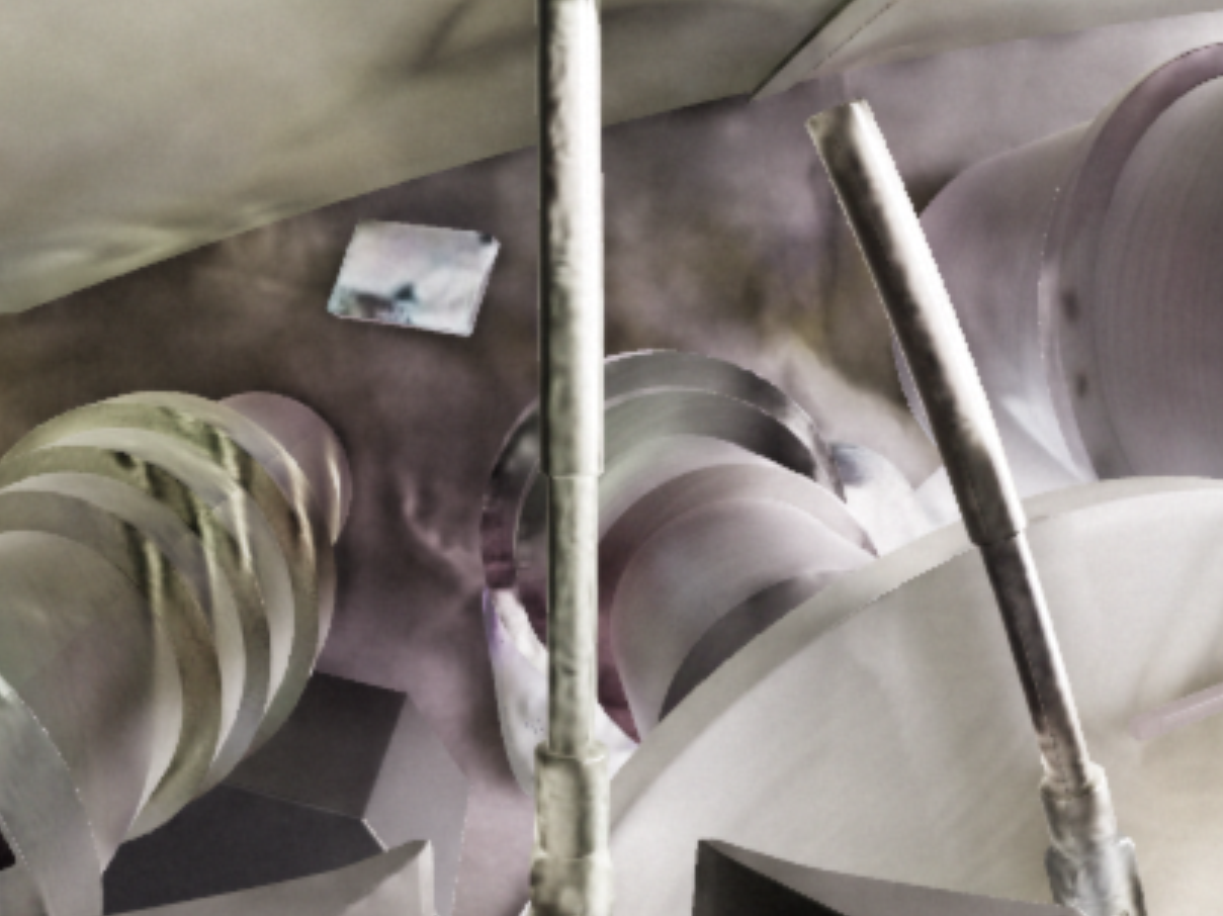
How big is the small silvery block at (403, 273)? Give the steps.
True size: about 10.1 cm
Edges: (343, 265), (484, 285)
Size in pixels = sqrt((484 - 343)^2 + (285 - 265)^2) = 142 px
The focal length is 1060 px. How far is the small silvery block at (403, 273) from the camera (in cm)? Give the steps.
Distance = focal length * true size / size in pixels = 1060 * 10.1 / 142 = 75.4 cm
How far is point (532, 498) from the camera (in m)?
0.652
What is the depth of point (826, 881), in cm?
10.0
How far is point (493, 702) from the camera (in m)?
0.806
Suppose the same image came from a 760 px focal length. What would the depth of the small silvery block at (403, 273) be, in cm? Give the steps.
Distance = focal length * true size / size in pixels = 760 * 10.1 / 142 = 54.1 cm
